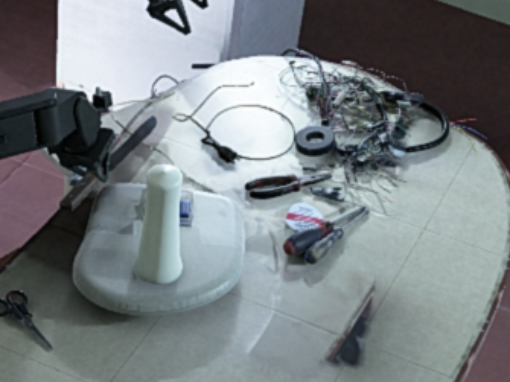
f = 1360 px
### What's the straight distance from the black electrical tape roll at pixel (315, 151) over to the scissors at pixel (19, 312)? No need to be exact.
2 ft

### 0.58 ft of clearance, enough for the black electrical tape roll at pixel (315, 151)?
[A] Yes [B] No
A

